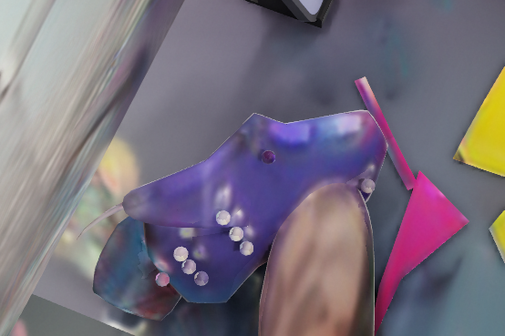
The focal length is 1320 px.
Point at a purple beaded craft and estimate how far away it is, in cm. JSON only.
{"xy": [181, 218], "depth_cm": 78.1}
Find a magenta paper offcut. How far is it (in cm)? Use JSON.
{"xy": [440, 217], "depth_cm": 85.3}
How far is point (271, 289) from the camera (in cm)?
80.8
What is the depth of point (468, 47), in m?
0.889
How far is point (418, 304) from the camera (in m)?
0.839
